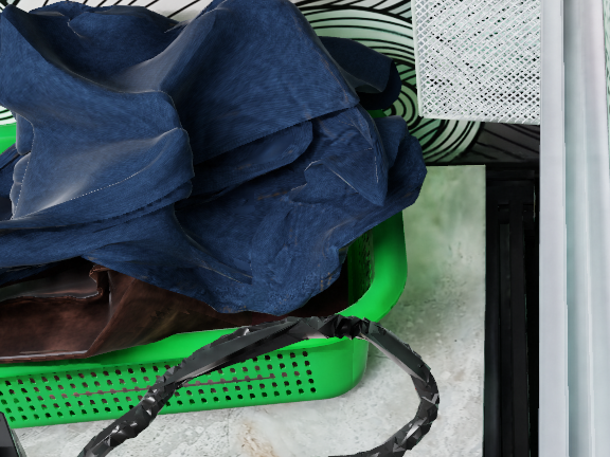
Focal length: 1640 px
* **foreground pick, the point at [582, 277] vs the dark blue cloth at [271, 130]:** point at [582, 277]
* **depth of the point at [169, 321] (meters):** 1.039
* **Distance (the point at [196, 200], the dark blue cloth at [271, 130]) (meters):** 0.067
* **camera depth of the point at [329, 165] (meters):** 1.034
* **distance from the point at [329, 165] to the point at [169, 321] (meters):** 0.141
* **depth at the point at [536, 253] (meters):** 1.275
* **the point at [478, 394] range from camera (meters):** 1.110
